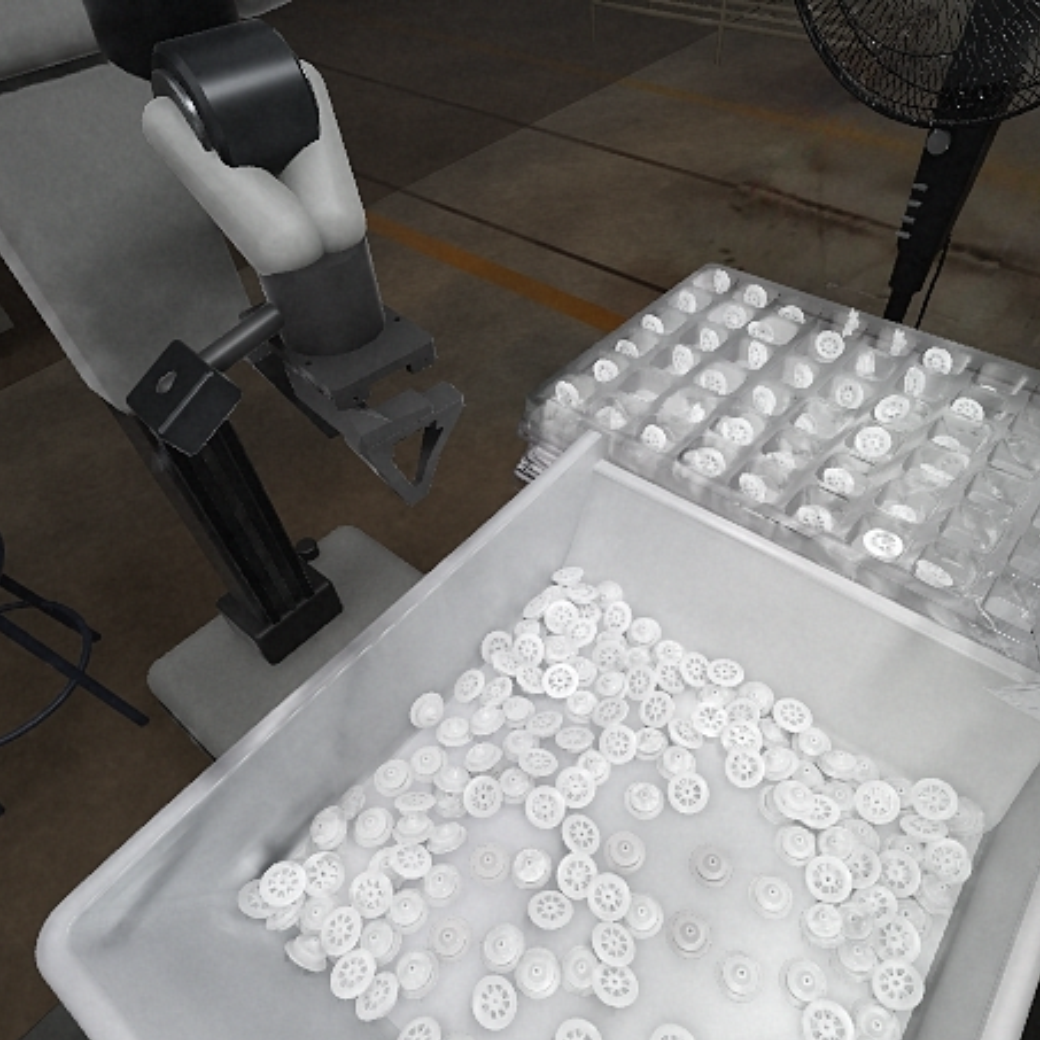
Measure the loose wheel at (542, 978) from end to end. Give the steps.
True size ≈ 2.8 cm
Edge pixels: (521, 957), (555, 991)
Apparent size = √((555 - 521)² + (991 - 957)²) = 48 px
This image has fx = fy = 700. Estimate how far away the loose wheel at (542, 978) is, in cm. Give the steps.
Distance = focal length × true size / apparent size = 700 × 2.8 / 48 = 40.8 cm
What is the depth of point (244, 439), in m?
1.892
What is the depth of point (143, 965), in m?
0.362
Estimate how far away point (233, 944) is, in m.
0.412
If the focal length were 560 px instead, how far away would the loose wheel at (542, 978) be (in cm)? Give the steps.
Distance = focal length × true size / apparent size = 560 × 2.8 / 48 = 32.7 cm
